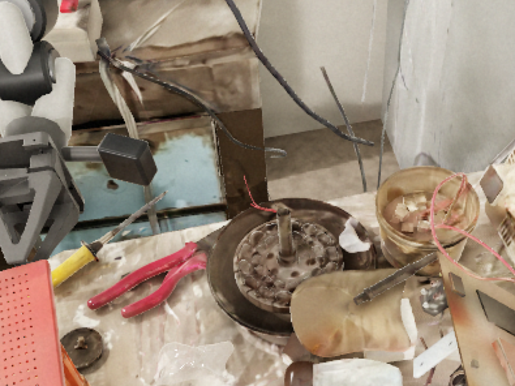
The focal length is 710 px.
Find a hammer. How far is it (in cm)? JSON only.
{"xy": [320, 384], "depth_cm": 71.0}
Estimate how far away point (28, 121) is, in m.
0.632
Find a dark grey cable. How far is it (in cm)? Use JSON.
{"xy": [234, 9], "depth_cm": 82.1}
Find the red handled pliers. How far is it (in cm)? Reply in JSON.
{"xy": [191, 262], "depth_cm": 84.9}
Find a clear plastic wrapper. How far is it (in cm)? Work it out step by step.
Position in the image: (184, 365)
Opposite edges: (159, 363), (226, 361)
Size in the image = √((226 - 159)² + (363 - 361)²) = 67 px
Real size ≈ 7.4 cm
Distance = focal length · real size / size in the image = 710 · 7.4 / 67 = 78.4 cm
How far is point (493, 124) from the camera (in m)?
1.270
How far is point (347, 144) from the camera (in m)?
2.098
